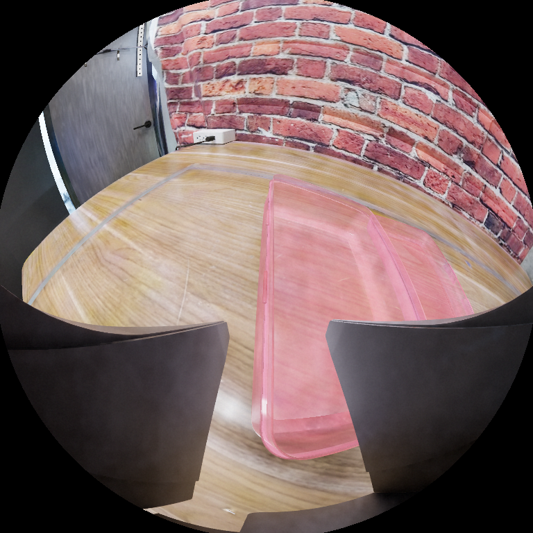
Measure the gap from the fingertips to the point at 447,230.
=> 43.0 cm.
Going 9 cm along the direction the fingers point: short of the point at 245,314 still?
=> Nope.
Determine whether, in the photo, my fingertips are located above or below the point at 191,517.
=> Above.
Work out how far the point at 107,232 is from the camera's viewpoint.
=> 21.5 cm.
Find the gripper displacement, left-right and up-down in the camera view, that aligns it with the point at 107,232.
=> Left: 25.4 cm; up: 1.1 cm.
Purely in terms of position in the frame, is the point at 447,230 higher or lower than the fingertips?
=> Higher.
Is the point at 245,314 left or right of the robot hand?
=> Left.
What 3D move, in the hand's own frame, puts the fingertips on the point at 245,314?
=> Left: 2.3 cm; down: 3.6 cm; forward: 4.8 cm.
